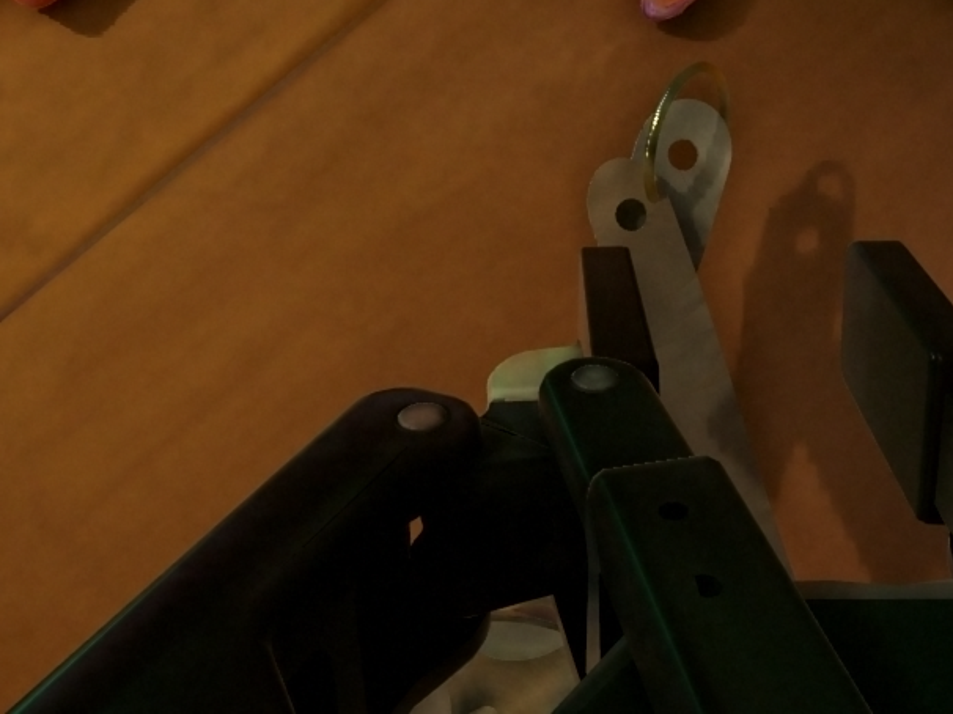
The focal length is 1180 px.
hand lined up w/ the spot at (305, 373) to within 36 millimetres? No
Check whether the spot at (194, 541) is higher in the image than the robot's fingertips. No.
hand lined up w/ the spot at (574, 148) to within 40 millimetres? Yes
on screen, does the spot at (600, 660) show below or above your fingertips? In the shot, the spot at (600, 660) is below the fingertips.
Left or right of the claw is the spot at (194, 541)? Left for the spot at (194, 541).
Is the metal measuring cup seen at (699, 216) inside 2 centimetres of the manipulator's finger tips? No
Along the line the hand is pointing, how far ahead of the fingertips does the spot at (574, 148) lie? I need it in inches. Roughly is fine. 3 inches more.
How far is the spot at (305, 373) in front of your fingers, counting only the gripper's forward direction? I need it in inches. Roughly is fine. Something like 2 inches.
